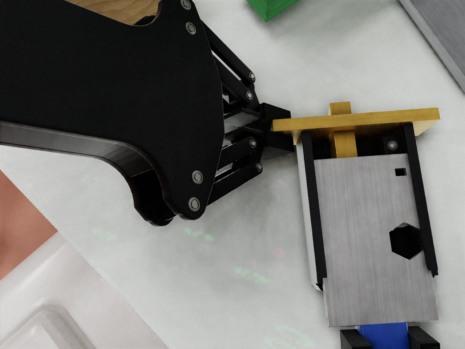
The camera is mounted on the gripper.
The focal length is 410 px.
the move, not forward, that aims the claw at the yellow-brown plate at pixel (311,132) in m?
left: 0.027 m, then up: 0.097 m

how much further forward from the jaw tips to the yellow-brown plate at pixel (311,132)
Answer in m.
0.012 m

